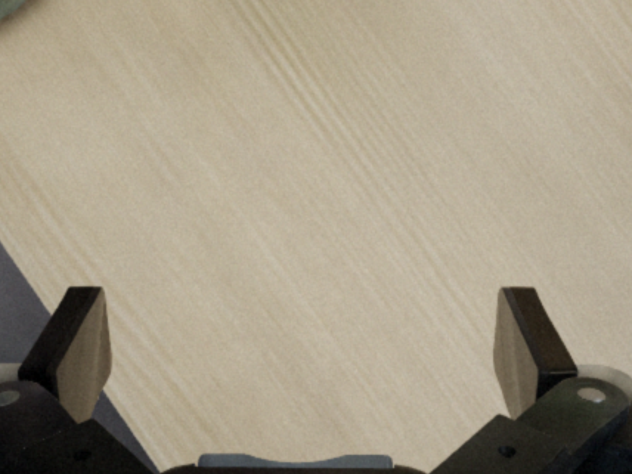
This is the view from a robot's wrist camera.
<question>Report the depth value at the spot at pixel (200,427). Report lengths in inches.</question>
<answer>15.3</answer>
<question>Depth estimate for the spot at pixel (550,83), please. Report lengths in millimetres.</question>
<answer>394</answer>
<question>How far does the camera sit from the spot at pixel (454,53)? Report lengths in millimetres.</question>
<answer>394</answer>
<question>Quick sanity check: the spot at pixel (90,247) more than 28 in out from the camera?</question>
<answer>No.</answer>
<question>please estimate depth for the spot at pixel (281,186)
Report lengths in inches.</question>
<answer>15.4</answer>
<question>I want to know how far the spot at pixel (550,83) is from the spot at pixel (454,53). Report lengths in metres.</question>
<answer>0.044</answer>
